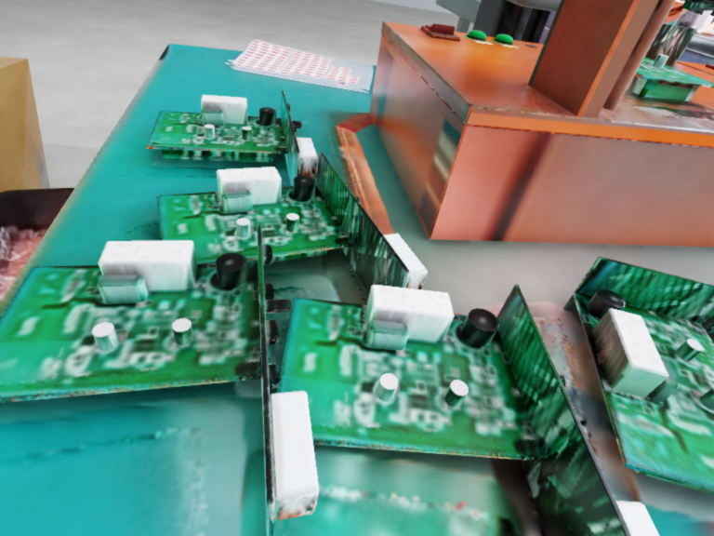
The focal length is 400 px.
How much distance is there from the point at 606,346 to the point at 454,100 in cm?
12.8

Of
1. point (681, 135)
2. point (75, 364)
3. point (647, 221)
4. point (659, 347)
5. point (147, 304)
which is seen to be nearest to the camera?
point (75, 364)

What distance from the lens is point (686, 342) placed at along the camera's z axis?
0.525ft

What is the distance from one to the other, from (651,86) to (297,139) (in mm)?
212

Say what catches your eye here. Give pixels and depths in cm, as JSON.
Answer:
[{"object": "circuit board", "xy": [366, 397], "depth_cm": 12.7}, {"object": "sticker sheet", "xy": [293, 59], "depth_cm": 47.1}]

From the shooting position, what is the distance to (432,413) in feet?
0.415

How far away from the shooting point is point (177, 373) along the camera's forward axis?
0.124 meters

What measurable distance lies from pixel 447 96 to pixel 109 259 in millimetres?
168

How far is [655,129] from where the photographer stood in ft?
0.649

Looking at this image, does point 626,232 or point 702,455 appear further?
point 626,232

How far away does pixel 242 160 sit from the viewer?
0.858 feet

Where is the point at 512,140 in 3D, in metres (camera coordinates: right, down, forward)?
(0.075, -0.061, 0.191)

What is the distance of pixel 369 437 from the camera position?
11.7cm

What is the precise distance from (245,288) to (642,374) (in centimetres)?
14.7

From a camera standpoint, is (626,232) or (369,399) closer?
(369,399)

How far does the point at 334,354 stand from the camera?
5.46 inches

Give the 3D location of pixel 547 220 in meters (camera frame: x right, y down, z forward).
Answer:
(0.109, -0.027, 0.227)

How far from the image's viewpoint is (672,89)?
24.0 centimetres
